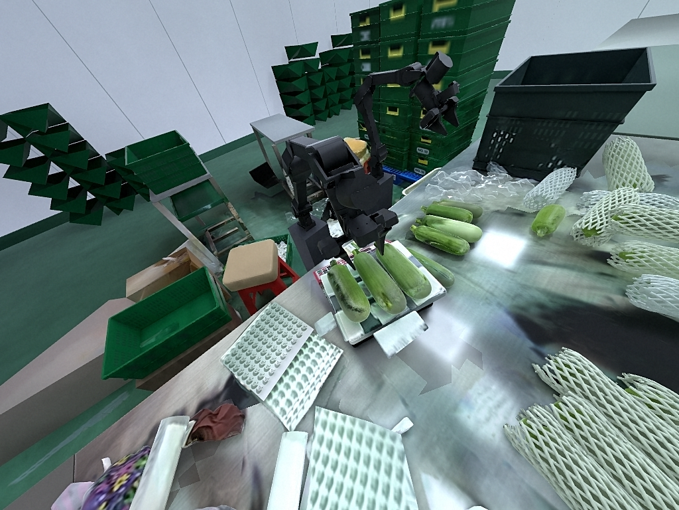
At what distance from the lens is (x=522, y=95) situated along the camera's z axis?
774 millimetres

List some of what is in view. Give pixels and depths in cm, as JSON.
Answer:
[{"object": "green gourd", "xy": [345, 289], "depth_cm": 49.3}, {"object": "netted courgette", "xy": [555, 460], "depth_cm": 34.2}, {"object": "tall dark crate", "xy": [554, 128], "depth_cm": 77.7}, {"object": "plastic crate", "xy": [178, 324], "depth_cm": 125.4}, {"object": "netted gourd", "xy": [665, 222], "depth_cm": 53.7}]

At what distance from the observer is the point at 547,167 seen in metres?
0.863

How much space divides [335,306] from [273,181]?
192.3 centimetres

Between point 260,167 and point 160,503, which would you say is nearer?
point 160,503

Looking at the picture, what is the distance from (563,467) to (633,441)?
0.465 feet

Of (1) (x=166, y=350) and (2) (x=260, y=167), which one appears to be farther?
(2) (x=260, y=167)

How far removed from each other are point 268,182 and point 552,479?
2.342 meters

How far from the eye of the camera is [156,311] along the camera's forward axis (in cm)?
126.3

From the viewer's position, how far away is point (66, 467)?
48.0 cm

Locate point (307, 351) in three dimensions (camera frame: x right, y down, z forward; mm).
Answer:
(-92, 276, 571)

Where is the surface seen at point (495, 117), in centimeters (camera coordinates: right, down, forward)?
(67.2, -59.2, 85.9)

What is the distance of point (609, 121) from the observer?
0.686m

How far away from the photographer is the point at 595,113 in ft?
2.277

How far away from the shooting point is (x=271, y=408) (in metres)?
0.494

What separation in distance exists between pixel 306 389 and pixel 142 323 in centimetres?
136.9

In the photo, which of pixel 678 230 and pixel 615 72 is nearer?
pixel 678 230

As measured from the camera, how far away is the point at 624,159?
716 mm
